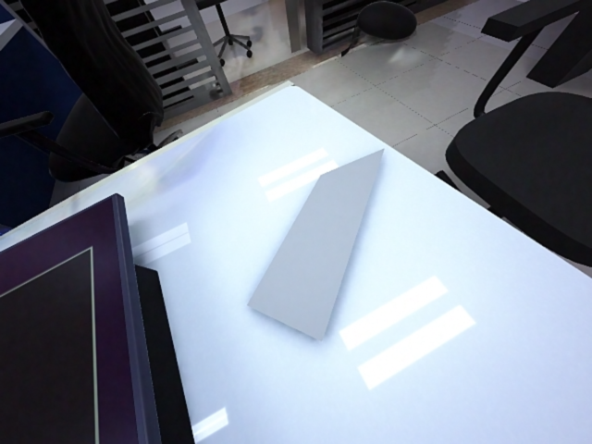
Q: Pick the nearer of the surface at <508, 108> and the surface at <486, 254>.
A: the surface at <486, 254>
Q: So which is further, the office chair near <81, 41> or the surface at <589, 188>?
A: the office chair near <81, 41>
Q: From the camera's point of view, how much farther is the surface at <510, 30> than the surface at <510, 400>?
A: 29cm
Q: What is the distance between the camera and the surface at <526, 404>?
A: 12cm
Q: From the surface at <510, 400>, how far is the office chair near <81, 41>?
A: 122cm
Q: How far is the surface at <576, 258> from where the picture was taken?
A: 41cm
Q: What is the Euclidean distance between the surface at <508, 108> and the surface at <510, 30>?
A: 26cm
